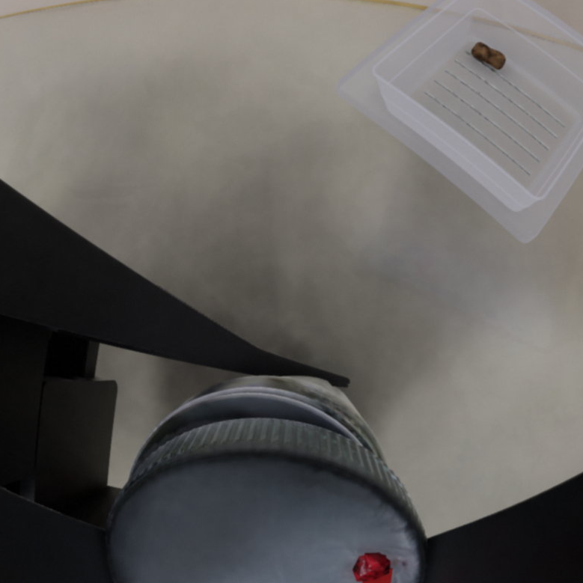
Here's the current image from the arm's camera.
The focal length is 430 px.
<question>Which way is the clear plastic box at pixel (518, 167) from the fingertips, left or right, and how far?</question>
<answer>Just about 0.116m to the right.</answer>
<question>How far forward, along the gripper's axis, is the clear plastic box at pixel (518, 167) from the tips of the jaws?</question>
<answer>Approx. 0.124m.</answer>
